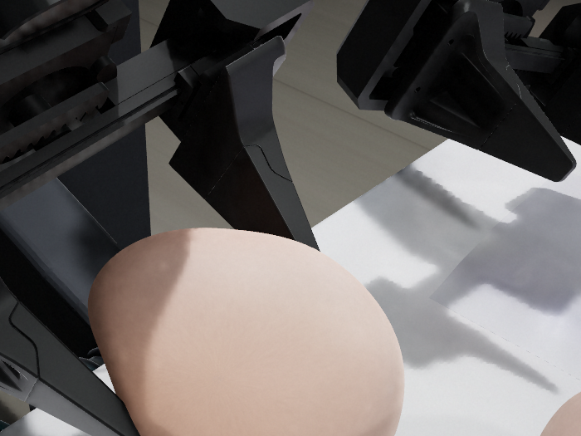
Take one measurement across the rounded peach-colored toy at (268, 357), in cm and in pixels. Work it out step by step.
Real span ≈ 7.1 cm
Opposite edges: (136, 427), (376, 301)
Span in pixels = √((376 − 136)² + (427 − 301)²) = 271 px
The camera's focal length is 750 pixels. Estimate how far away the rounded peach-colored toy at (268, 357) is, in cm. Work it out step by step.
Depth = focal length × real span / span in pixels = 750 × 7.1 / 271 = 19.6 cm
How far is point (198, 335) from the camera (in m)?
0.186
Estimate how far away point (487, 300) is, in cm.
38.5
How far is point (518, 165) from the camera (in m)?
0.314
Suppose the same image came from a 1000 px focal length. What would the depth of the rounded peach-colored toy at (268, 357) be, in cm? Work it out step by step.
Depth = focal length × real span / span in pixels = 1000 × 7.1 / 271 = 26.2 cm
